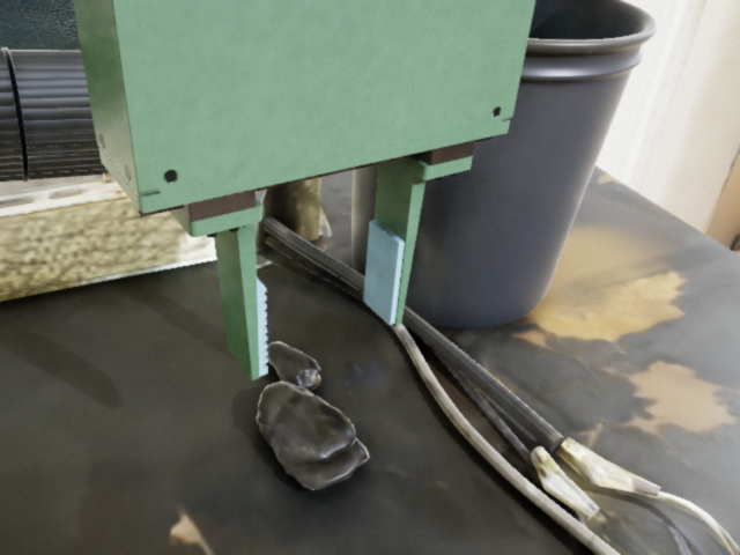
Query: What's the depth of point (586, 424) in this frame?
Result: 37.9 centimetres
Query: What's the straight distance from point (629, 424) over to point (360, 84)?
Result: 26.6 centimetres
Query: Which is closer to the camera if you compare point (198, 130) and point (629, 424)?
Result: point (198, 130)
